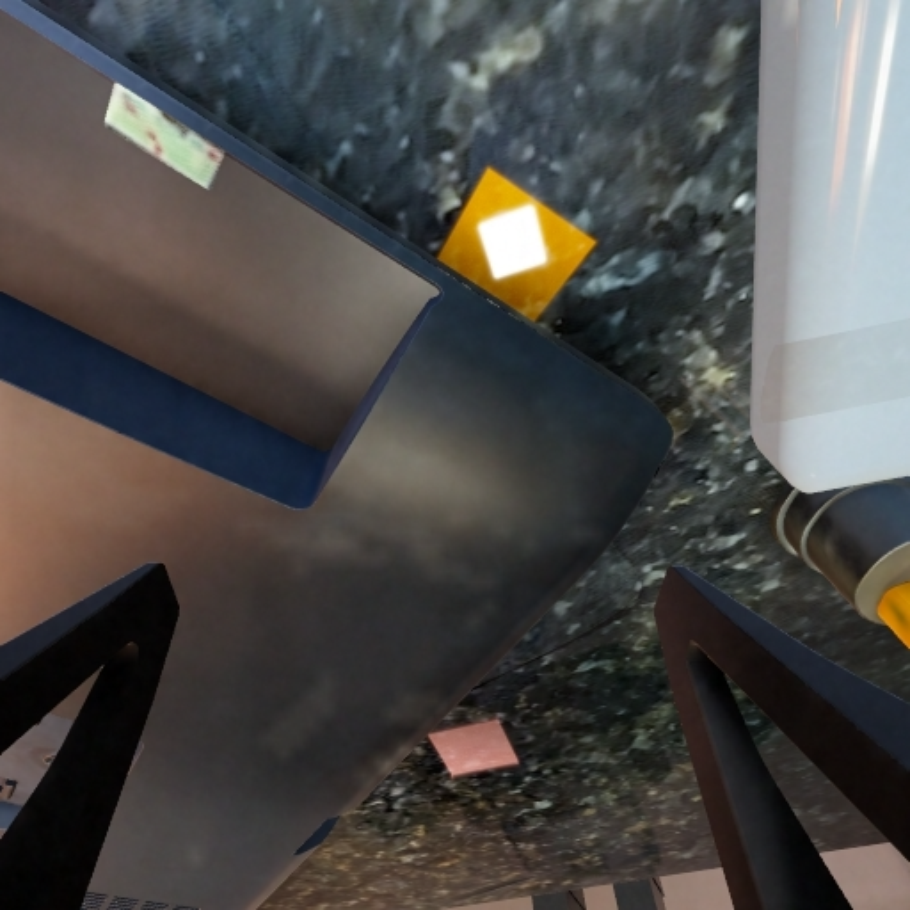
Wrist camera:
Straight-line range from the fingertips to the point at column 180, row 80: 5 inches.
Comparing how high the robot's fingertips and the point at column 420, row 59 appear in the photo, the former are lower.
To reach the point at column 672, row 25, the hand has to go right.
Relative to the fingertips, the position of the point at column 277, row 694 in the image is lower.
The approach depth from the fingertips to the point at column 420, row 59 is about 3 inches.
